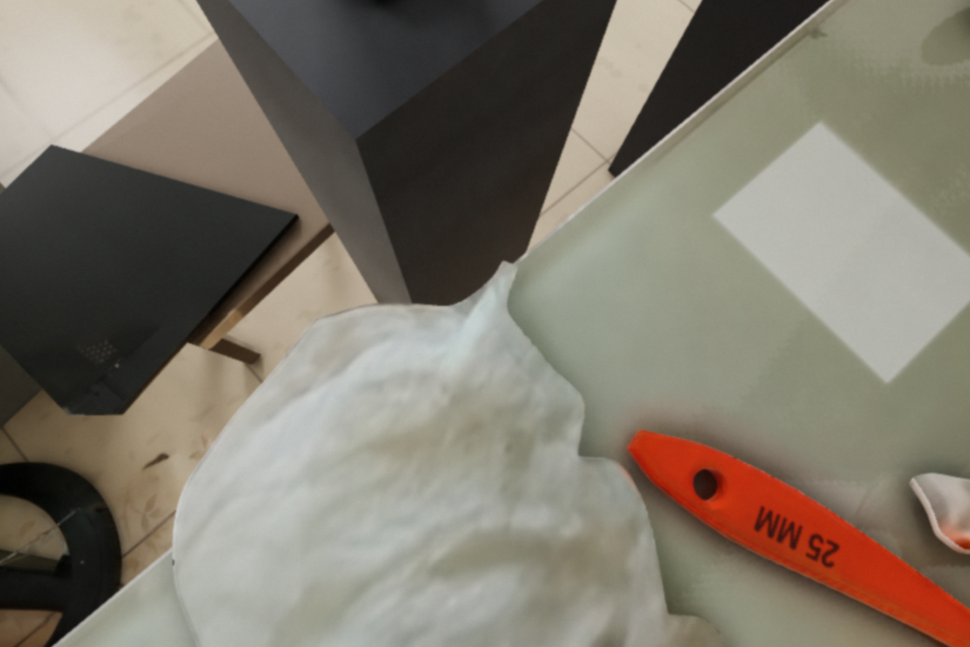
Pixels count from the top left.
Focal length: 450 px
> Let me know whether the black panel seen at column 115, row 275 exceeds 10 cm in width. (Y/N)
Y
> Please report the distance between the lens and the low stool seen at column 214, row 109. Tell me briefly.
About 57.6 cm.
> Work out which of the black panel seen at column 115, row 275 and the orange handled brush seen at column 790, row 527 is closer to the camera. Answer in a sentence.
I'd say the orange handled brush.
